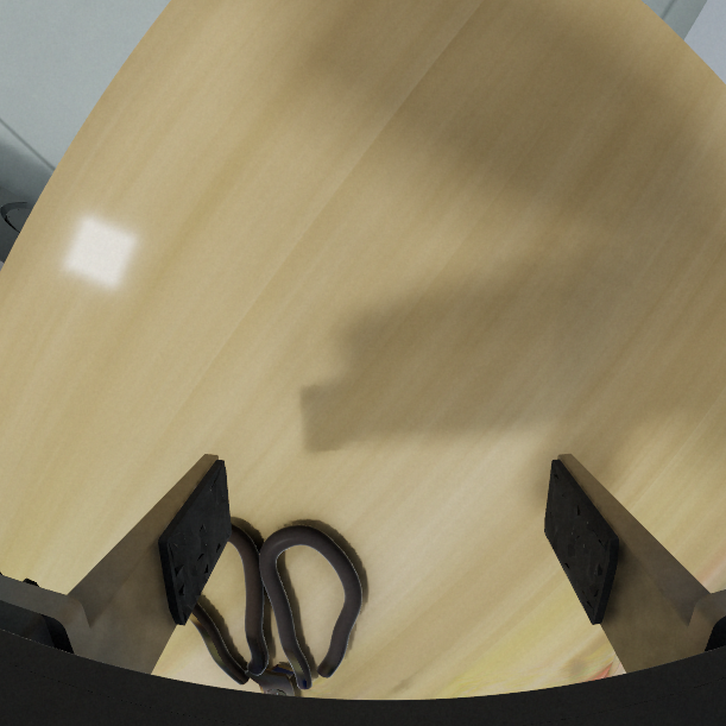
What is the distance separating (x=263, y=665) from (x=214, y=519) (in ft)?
0.426

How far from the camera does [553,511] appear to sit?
0.138 metres

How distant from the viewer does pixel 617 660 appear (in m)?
0.235

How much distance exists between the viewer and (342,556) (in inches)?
7.91

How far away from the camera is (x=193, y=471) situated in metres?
0.135

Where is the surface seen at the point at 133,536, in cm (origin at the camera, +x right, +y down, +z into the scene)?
(-4.6, 3.7, 10.2)

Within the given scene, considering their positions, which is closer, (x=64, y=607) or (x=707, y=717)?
(x=707, y=717)

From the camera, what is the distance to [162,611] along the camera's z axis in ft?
0.337

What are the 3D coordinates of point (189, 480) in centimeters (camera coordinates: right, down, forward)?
(-4.2, 3.0, 12.9)

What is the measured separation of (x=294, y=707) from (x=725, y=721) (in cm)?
4.7

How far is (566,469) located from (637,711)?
0.294ft

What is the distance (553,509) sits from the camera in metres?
0.138

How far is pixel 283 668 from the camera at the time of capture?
226 millimetres

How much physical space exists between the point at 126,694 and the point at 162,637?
0.055 metres

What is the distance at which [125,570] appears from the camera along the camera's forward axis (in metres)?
0.090

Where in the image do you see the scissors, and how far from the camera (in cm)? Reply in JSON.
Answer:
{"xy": [314, 538], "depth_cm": 19.6}
